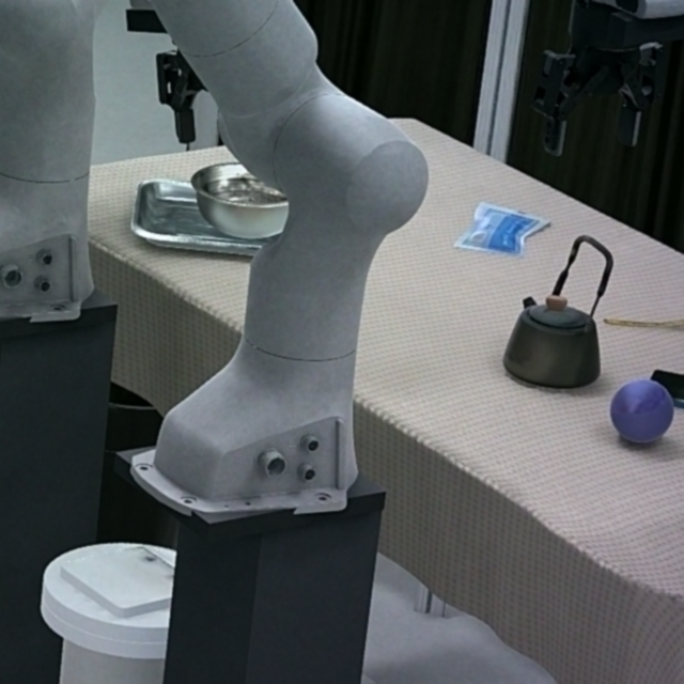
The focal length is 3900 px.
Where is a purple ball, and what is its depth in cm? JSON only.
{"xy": [642, 405], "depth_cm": 393.0}
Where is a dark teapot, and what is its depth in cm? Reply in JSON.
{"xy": [542, 344], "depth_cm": 406.4}
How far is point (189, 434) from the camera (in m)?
3.703
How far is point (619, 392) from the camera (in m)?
3.951
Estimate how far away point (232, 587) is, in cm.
377.1
